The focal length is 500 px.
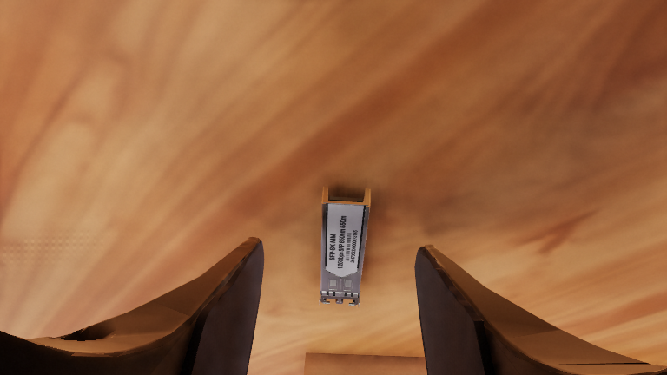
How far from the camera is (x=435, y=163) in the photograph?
0.436 feet

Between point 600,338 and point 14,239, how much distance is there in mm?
227

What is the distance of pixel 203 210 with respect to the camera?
0.507ft

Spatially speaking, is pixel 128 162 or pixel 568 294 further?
pixel 568 294

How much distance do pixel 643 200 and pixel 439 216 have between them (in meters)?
0.056

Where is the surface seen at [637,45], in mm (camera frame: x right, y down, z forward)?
(62, -29, 103)

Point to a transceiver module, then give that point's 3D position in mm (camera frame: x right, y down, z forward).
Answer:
[336, 250], at (1, 19, 152)

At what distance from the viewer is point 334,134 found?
127mm

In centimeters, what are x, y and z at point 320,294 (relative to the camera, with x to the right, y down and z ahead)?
(-0.4, 3.7, 17.2)

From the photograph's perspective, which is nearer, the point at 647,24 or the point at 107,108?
the point at 647,24

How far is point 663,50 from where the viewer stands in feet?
0.340

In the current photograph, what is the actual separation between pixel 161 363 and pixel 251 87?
0.066 meters

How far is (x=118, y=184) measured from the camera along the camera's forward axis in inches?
5.79

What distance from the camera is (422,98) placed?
11.6 centimetres

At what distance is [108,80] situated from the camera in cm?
11.7

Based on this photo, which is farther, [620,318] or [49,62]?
[620,318]

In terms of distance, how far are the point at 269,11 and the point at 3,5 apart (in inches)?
2.18

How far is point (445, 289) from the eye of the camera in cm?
10.9
